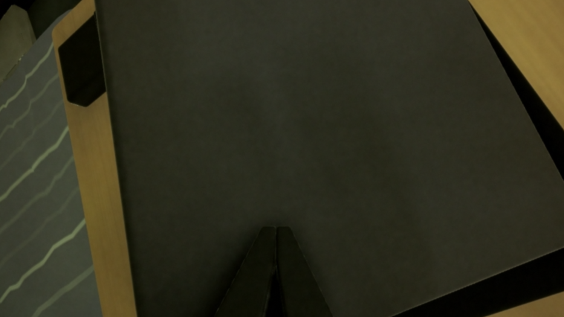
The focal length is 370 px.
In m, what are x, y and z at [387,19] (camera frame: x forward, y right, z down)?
(0.199, 0.057, -0.075)

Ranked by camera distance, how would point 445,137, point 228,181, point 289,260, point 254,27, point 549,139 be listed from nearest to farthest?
point 289,260, point 228,181, point 254,27, point 445,137, point 549,139

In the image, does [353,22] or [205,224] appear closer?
[205,224]

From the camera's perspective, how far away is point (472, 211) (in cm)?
16.6

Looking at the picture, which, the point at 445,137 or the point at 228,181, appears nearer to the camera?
the point at 228,181

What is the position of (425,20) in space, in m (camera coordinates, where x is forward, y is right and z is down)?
(0.215, 0.084, -0.081)

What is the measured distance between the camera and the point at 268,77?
14.9 centimetres

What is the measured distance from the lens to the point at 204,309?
0.344 ft

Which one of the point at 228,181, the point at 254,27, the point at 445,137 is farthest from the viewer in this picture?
the point at 445,137

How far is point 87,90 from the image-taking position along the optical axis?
0.565 metres

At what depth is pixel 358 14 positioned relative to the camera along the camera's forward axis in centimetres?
19.1

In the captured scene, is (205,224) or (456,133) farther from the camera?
(456,133)

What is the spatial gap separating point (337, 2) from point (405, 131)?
7.5 centimetres

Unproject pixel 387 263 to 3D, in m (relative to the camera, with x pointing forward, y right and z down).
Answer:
(0.136, 0.039, 0.039)

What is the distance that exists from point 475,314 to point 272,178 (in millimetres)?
188

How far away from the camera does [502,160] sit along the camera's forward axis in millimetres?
191

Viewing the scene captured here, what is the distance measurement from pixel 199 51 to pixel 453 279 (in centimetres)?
13.3

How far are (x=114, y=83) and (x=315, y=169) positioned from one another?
76 millimetres

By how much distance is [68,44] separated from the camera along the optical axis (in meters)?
0.597

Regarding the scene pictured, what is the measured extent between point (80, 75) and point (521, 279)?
0.607 meters

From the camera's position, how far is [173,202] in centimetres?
11.3

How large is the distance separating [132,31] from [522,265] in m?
0.250

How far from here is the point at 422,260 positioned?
144 millimetres
